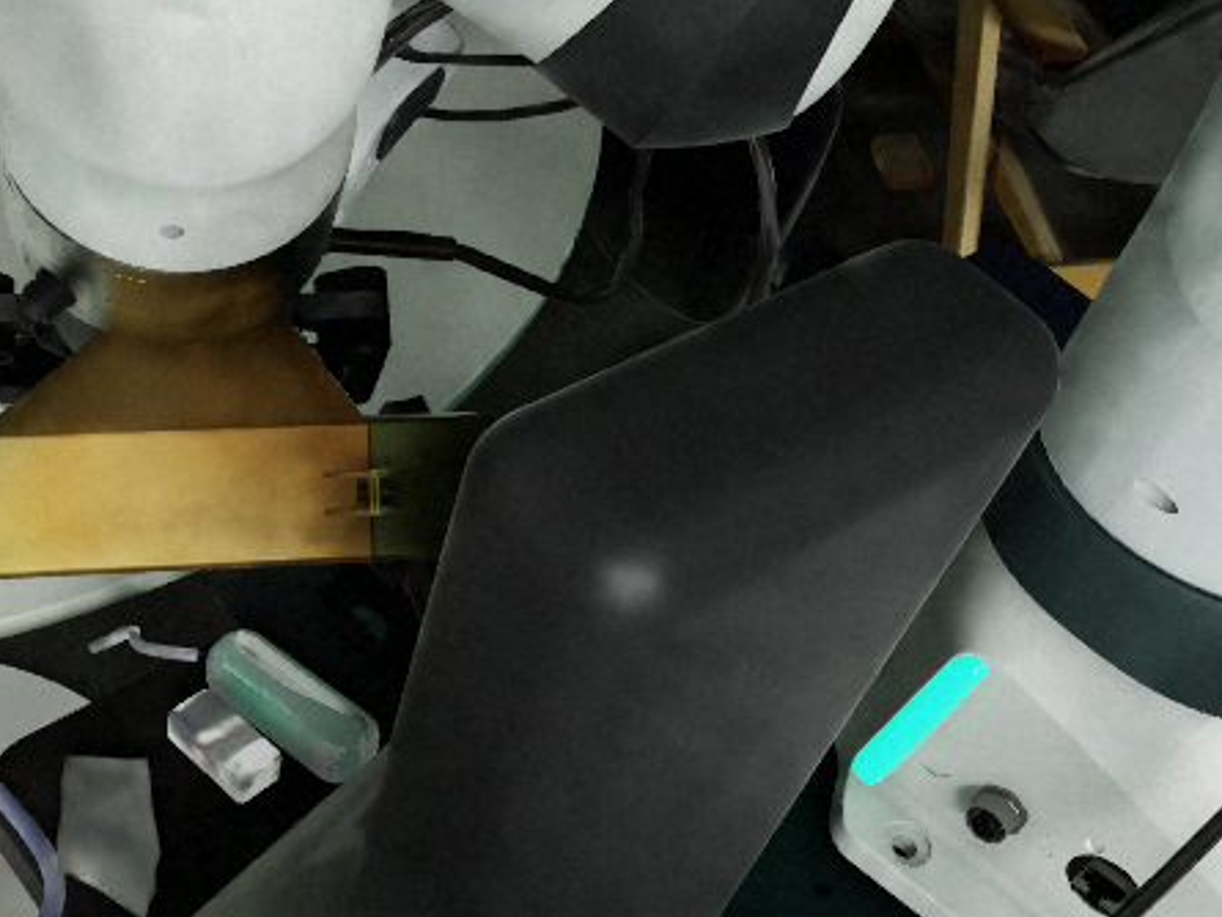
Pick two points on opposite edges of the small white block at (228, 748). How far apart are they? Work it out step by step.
True size: about 3.9 cm
Edge pixels: (181, 704), (266, 784)
Size in the image = sqrt((266 - 181)^2 + (784 - 704)^2) = 117 px
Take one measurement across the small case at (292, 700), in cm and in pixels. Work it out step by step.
True size: about 2.5 cm
Edge pixels: (267, 735), (312, 675)
Size in the image = sqrt((312 - 267)^2 + (735 - 675)^2) = 75 px
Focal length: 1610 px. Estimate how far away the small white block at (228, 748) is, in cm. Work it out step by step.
Depth = focal length * true size / size in the image = 1610 * 3.9 / 117 = 53.7 cm
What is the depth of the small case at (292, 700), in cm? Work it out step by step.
Depth = focal length * true size / size in the image = 1610 * 2.5 / 75 = 53.7 cm
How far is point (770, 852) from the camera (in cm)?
53.5
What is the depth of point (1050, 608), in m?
0.466
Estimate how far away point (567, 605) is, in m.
0.240
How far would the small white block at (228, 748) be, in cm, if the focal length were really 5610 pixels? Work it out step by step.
Depth = focal length * true size / size in the image = 5610 * 3.9 / 117 = 187.0 cm
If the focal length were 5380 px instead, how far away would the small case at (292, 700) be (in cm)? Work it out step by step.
Depth = focal length * true size / size in the image = 5380 * 2.5 / 75 = 179.3 cm
